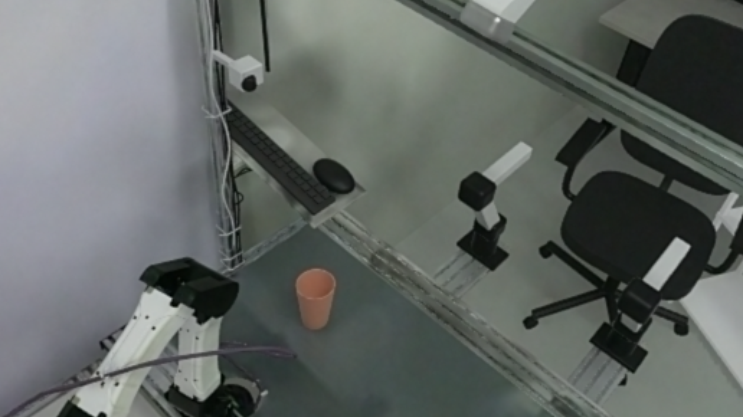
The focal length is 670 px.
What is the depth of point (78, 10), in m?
0.967
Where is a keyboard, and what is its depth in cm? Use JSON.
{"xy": [271, 151], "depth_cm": 134.8}
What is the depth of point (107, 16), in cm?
100.8
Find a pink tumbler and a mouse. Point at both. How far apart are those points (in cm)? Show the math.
Pink tumbler: at (318, 294), depth ≈ 145.8 cm
Mouse: at (334, 183), depth ≈ 133.4 cm
Difference across the image ≈ 25.1 cm
Depth difference = 145.8 − 133.4 = 12.4 cm
Distance = √(difference across the image² + depth difference²) = √(25.1² + 12.4²) = 28.0 cm
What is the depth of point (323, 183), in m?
1.339
